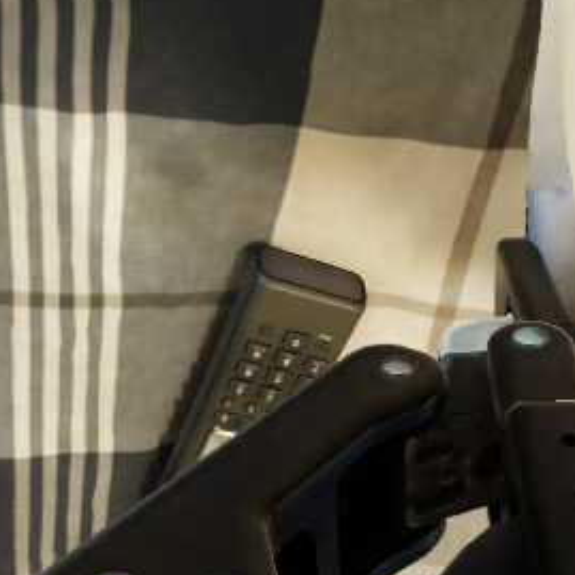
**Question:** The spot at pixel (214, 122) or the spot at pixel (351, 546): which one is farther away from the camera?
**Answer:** the spot at pixel (214, 122)

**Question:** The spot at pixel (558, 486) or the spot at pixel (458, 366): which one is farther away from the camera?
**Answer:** the spot at pixel (458, 366)

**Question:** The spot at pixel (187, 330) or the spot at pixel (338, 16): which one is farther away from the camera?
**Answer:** the spot at pixel (187, 330)

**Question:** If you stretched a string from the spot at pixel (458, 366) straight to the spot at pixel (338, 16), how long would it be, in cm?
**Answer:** 22.9 centimeters

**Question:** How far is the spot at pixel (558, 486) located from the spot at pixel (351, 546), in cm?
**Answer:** 4.2 centimeters

